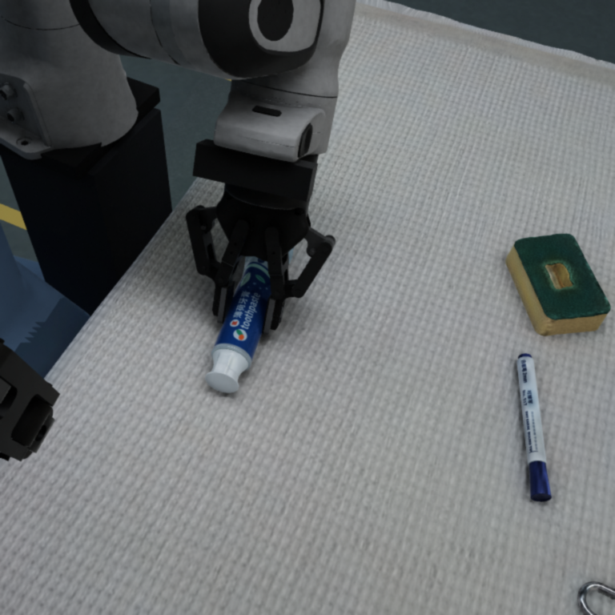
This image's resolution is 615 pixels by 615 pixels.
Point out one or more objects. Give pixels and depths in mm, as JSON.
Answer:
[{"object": "brass padlock", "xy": [606, 588], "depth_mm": 528}]

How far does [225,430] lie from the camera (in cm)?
59.3

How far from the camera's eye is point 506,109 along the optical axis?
909 mm

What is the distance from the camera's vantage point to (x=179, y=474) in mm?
565

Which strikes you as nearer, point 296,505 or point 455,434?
point 296,505

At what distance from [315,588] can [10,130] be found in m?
0.60

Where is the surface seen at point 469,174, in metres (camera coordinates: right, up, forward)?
(0.193, 0.159, 0.822)

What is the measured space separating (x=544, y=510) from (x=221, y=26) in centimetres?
44.7

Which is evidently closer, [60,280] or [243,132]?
[243,132]

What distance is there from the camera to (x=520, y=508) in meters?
0.57

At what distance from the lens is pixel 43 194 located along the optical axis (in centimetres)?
85.3

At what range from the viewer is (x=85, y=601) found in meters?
0.50

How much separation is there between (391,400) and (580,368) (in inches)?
7.50

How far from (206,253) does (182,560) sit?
0.849 ft

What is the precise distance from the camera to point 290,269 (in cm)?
70.8

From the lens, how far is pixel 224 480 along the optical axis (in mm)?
565

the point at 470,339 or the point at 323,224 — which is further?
the point at 323,224

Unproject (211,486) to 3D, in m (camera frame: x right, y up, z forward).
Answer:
(-0.079, -0.146, 0.561)
